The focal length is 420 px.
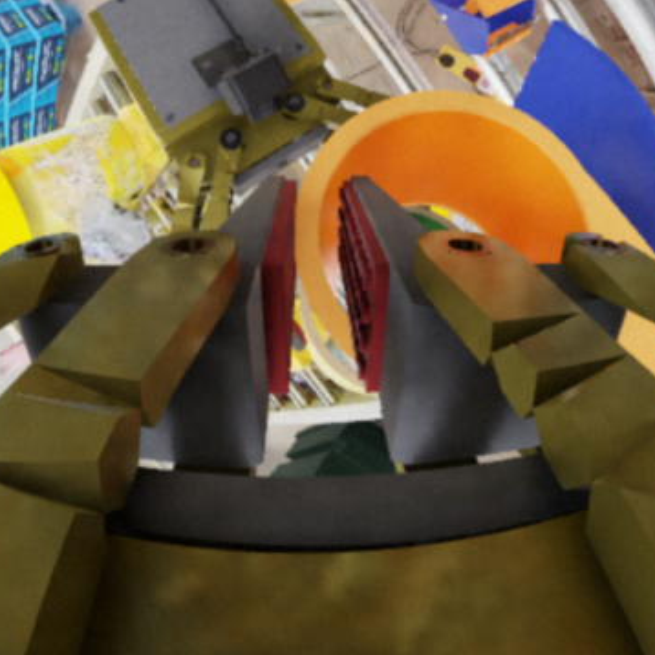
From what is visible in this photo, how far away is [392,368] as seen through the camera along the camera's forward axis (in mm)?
53

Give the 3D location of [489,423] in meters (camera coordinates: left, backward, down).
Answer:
(-0.020, -0.050, 0.013)

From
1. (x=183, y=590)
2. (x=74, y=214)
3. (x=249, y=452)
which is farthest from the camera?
(x=74, y=214)

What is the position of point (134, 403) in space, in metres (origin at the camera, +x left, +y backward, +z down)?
(0.011, -0.023, 0.005)

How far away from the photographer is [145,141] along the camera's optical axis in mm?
416

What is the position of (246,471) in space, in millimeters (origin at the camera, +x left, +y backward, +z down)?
(10, -52, 19)

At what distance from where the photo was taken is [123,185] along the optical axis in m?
0.426

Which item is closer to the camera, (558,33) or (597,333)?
(597,333)

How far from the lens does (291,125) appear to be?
17.9 cm

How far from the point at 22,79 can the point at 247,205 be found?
1.976m

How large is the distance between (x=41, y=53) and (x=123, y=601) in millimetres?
1998

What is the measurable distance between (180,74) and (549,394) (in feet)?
0.645

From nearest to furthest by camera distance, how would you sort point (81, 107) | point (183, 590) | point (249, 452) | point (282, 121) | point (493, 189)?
1. point (183, 590)
2. point (249, 452)
3. point (493, 189)
4. point (282, 121)
5. point (81, 107)

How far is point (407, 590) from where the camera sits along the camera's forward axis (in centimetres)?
1.7

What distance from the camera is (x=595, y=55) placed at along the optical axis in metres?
0.095

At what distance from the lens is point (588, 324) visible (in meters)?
0.028

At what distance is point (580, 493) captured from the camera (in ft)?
0.072

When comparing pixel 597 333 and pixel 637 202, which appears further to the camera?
pixel 637 202

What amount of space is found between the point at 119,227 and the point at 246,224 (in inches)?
14.94

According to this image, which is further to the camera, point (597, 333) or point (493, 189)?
point (493, 189)

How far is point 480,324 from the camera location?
3.1 cm

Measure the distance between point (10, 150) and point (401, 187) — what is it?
41.4cm

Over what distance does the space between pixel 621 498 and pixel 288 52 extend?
0.207 metres
